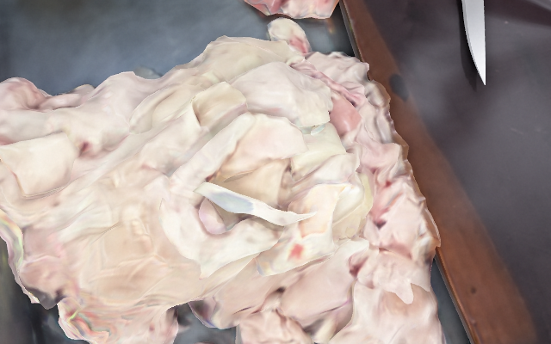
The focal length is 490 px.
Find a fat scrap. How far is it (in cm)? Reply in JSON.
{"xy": [23, 157], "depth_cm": 34.4}
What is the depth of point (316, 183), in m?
0.315
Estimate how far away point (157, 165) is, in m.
0.319
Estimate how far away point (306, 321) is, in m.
0.399
